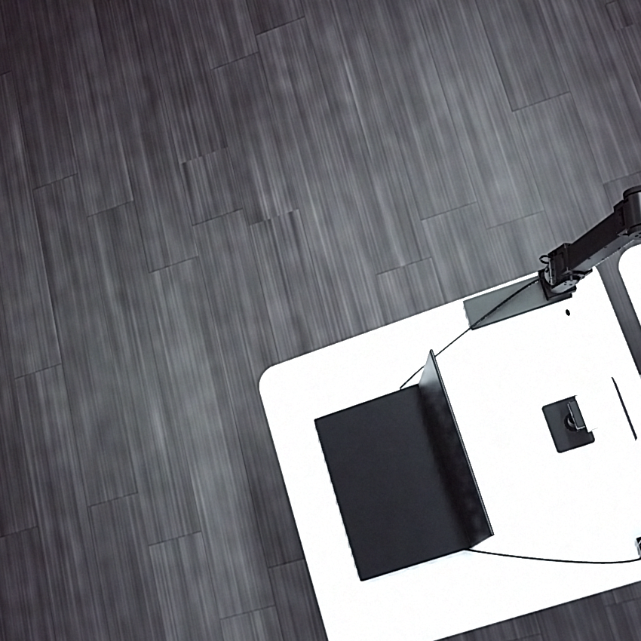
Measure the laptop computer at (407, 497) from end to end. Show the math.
Physical span ≈ 37.9 cm
Edges: (374, 398), (428, 561)
Apparent span = sqrt((428 - 374)^2 + (561 - 398)^2) = 172 px
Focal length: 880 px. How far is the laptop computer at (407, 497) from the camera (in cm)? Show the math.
Depth = focal length * physical span / apparent span = 880 * 37.9 / 172 = 193.9 cm
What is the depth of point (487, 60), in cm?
291.9
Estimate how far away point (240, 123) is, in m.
3.097
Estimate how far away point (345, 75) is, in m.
3.034
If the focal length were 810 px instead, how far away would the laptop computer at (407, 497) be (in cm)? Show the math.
Depth = focal length * physical span / apparent span = 810 * 37.9 / 172 = 178.5 cm
